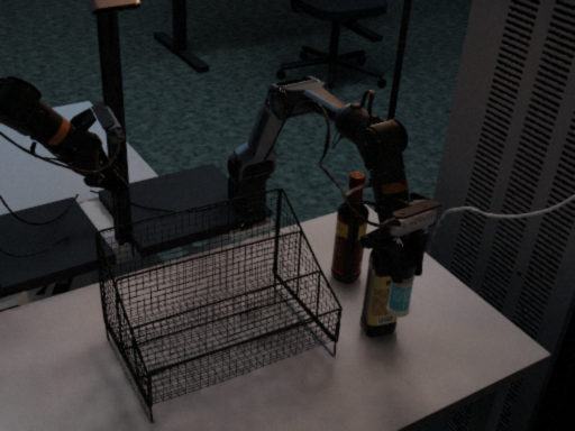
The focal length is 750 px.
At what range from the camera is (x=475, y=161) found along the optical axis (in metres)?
1.685

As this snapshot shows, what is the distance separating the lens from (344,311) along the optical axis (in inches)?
57.89

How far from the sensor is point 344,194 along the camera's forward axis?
1.126m

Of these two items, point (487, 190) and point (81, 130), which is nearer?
point (81, 130)

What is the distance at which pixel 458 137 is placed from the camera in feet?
5.616

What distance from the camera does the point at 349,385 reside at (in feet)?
4.276

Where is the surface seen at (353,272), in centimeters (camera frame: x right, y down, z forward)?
(13.4, 11.6, 152.4)

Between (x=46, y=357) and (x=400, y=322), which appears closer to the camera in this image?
(x=46, y=357)

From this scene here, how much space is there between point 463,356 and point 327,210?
6.008 ft

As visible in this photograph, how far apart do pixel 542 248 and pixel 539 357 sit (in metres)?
0.280

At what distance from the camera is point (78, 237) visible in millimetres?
1562

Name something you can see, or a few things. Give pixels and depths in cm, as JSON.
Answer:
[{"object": "black wire rack", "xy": [139, 397], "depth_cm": 124.6}, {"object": "small seasoning bottle", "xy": [401, 293], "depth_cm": 123.2}]

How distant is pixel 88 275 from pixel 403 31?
0.917 meters

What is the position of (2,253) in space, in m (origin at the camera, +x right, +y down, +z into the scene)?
(-0.574, 0.076, 1.502)

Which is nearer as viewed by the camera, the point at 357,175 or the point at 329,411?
the point at 329,411

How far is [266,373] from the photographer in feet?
4.321

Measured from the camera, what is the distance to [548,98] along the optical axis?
4.819 feet
